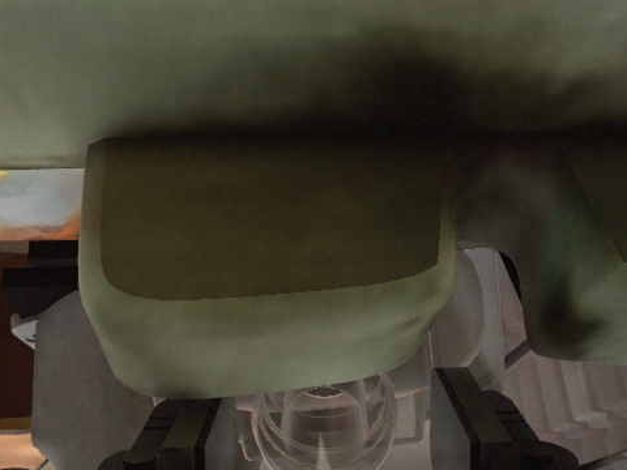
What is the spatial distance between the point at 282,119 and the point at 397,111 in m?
0.017

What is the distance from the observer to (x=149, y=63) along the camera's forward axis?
0.324 feet

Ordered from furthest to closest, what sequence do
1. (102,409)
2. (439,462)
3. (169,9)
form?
(102,409) > (439,462) > (169,9)

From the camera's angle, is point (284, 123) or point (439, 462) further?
point (439, 462)

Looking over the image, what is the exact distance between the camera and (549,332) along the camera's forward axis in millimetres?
127

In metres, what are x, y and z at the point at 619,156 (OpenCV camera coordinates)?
(0.049, -0.013, 0.119)

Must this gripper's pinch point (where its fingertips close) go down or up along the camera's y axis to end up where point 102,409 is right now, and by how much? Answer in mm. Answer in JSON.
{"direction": "down", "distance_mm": 57}

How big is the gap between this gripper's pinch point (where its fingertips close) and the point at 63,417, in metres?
0.319

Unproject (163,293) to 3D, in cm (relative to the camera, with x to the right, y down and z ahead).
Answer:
(-2.0, 0.8, 10.1)

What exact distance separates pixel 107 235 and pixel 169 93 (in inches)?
0.84

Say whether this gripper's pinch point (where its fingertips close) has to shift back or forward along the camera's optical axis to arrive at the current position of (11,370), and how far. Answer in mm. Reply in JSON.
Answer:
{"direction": "forward", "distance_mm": 651}

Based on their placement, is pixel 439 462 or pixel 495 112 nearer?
pixel 495 112

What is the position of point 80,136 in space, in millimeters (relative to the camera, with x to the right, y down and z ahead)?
(-34, -15, 113)

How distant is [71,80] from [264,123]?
0.028 metres

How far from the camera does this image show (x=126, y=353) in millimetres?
110

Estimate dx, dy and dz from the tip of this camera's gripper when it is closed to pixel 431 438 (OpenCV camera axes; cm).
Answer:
(2.0, 0.4, 0.4)

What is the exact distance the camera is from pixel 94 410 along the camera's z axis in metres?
0.415

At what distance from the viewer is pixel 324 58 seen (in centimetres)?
10.1

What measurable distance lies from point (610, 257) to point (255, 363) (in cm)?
5.5

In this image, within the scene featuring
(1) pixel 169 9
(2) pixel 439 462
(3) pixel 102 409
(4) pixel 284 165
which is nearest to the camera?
(1) pixel 169 9

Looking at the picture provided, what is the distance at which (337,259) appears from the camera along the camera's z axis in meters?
0.106

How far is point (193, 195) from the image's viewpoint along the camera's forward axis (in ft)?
0.358

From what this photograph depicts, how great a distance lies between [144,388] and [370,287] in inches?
1.72

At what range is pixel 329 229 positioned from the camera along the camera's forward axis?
10.8cm

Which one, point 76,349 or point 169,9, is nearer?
point 169,9

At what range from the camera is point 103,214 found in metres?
0.106
